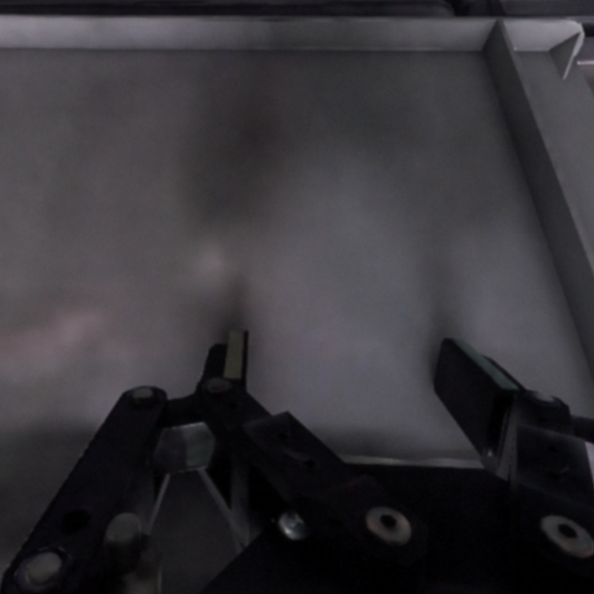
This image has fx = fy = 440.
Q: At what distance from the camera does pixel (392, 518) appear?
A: Roughly 0.067 m
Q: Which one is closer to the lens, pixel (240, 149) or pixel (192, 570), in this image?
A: Pixel (192, 570)
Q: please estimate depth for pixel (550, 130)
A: Roughly 0.233 m
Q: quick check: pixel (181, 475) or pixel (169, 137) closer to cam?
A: Pixel (181, 475)
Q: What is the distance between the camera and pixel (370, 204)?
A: Roughly 0.203 m
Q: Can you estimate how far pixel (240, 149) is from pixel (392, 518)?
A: Roughly 0.181 m
